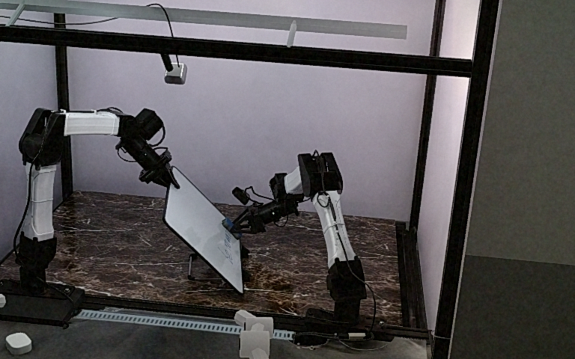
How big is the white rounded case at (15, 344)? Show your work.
True size ≈ 5.8 cm
Edges: (5, 344), (31, 344)
Size in the image = 31 - 5 = 26 px
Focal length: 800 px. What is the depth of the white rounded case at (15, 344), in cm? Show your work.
Depth = focal length · true size / size in the image = 800 · 5.8 / 26 = 178.5 cm
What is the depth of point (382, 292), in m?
2.18
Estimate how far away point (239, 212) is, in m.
2.66
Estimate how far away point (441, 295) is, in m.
1.63
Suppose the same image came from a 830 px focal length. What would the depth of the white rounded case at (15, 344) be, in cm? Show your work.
Depth = focal length · true size / size in the image = 830 · 5.8 / 26 = 185.2 cm
